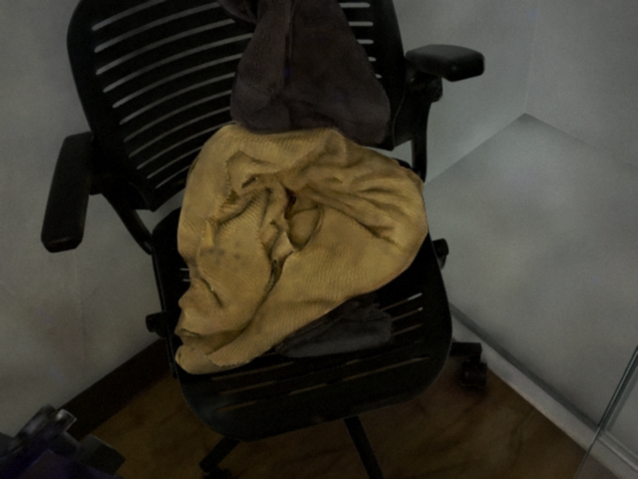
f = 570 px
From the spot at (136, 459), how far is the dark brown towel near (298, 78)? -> The distance of the spot at (136, 459) from the dark brown towel near (298, 78) is about 91.5 centimetres.
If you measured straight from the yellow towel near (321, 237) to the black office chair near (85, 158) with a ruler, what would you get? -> The segment joining the yellow towel near (321, 237) and the black office chair near (85, 158) has a length of 36.0 centimetres.
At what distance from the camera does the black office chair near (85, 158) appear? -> The camera sees the black office chair near (85, 158) at a depth of 80.5 centimetres.
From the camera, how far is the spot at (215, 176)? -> The distance from the camera to the spot at (215, 176) is 87.3 centimetres.
